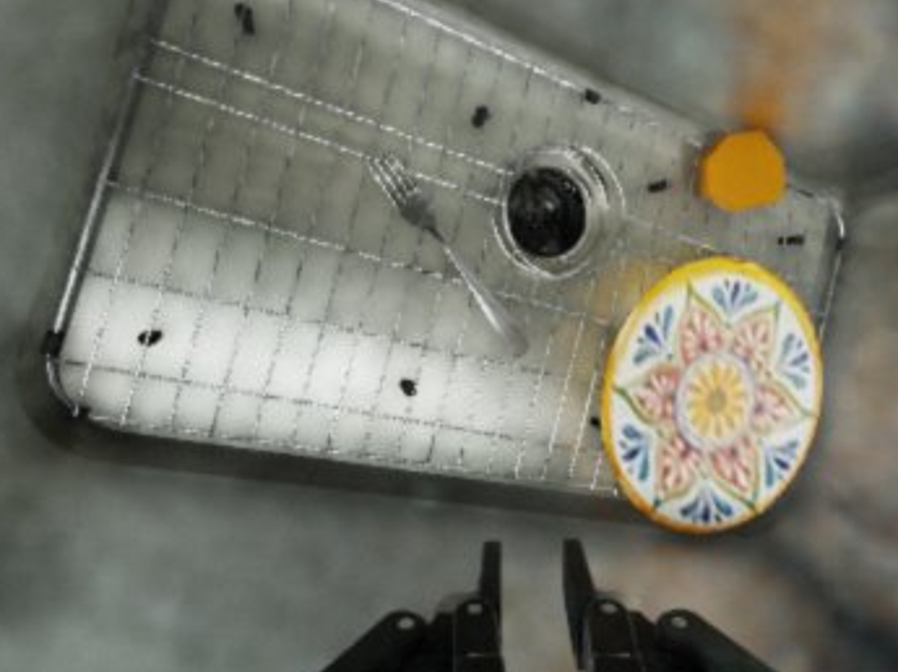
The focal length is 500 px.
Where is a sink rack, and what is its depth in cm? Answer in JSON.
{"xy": [409, 392], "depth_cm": 40.3}
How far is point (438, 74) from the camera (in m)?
0.430
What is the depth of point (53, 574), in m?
0.231
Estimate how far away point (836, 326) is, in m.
0.565
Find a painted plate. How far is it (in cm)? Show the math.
Position in the image: (688, 451)
Edges: (710, 258), (710, 530)
Size in pixels = 530 - 258 = 272 px
Actual size ≈ 26.8 cm
Depth = focal length * actual size / size in pixels = 500 * 26.8 / 272 = 49.3 cm
